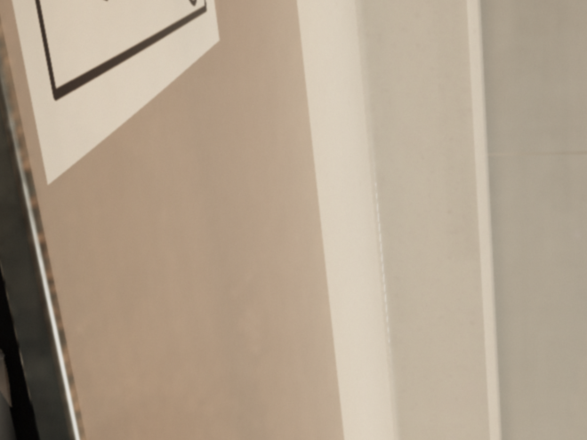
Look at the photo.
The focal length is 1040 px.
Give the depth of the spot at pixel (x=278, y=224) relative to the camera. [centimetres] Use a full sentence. The distance between the camera and the spot at pixel (x=278, y=224) comes out to 23.9 cm.
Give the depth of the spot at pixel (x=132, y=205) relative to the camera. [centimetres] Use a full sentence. The distance between the camera and the spot at pixel (x=132, y=205) comes out to 12.6 cm.
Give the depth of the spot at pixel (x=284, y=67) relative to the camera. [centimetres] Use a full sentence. The distance between the camera and the spot at pixel (x=284, y=67) comes out to 26.7 cm.
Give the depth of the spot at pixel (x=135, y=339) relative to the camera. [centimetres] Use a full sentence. The distance between the camera and the spot at pixel (x=135, y=339) comes out to 12.3 cm.
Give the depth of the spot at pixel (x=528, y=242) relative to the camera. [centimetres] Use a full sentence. The distance between the camera and the spot at pixel (x=528, y=242) comes out to 49.2 cm.
